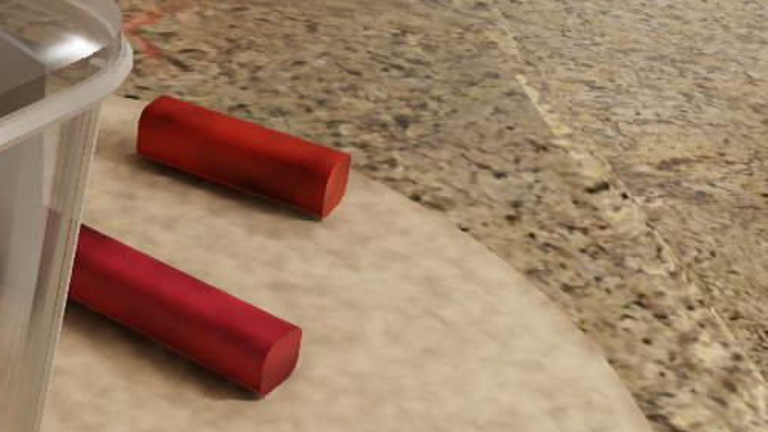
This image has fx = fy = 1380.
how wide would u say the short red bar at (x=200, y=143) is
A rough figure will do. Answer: 0.02 metres
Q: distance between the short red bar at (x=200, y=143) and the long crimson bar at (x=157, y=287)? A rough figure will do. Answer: 0.09 metres
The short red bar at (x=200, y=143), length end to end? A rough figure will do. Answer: 0.07 metres
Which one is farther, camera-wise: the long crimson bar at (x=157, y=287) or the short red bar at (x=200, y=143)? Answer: The short red bar
